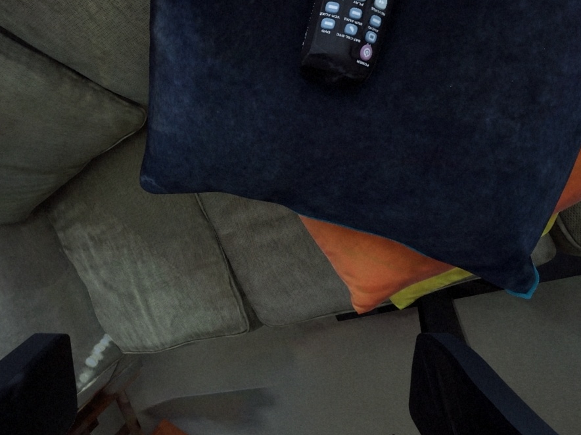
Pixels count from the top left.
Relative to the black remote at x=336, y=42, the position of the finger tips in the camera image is lower.
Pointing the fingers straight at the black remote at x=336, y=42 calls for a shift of 5 centimetres right and 11 centimetres up.
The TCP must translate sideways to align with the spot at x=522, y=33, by 17 centimetres right.
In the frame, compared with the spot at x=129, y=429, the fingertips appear higher.
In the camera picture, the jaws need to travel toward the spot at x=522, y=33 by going up.
